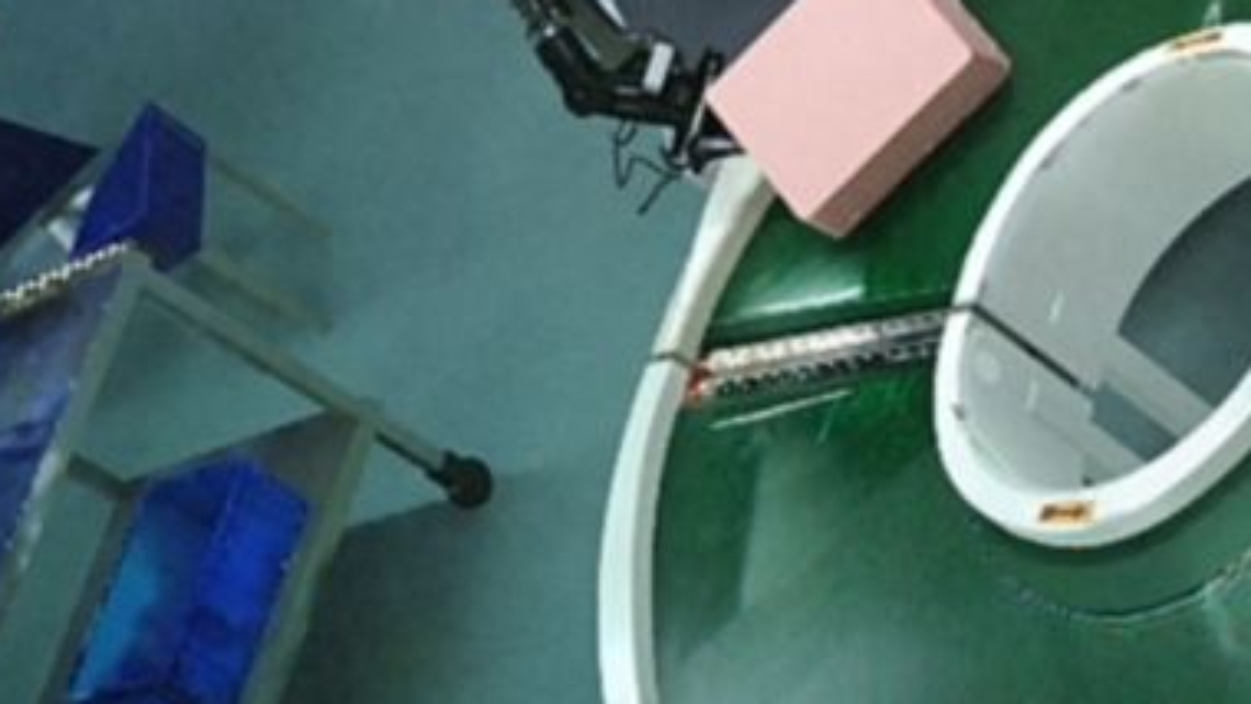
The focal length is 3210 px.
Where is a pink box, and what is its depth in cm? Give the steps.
Position in the image: (867, 41)
Edges: (787, 11), (926, 154)
Apparent size = √((926 - 787)² + (154 - 11)²) = 199 px
True size ≈ 24.0 cm
Distance = focal length · true size / apparent size = 3210 · 24.0 / 199 = 387.1 cm
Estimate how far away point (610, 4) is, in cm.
473.6
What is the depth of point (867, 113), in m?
3.812
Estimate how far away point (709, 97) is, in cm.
389.8
